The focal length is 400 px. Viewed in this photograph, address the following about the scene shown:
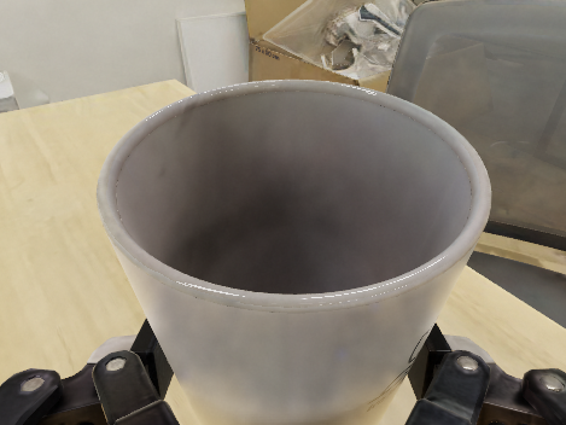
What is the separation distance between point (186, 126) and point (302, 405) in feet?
0.254

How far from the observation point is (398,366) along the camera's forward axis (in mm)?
88

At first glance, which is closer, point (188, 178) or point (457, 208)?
point (457, 208)

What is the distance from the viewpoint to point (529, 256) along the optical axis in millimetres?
1339

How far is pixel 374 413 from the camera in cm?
10.5

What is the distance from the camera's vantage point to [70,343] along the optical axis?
0.852ft

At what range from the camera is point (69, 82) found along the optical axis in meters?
1.432

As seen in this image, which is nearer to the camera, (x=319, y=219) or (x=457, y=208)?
(x=457, y=208)

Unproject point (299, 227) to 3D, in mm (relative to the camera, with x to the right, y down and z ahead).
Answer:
(7, 6, 154)

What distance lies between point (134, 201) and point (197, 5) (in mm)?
1695

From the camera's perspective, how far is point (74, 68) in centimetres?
141.8

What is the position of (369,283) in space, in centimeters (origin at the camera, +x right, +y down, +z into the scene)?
(3.2, 2.6, 15.0)

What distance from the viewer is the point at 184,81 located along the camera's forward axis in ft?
5.519

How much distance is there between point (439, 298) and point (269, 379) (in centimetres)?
3.5

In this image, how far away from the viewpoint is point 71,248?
332 mm

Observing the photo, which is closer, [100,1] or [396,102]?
[396,102]

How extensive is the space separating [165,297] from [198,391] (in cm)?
3.9

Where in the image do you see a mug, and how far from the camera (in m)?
[346,190], 0.136 m
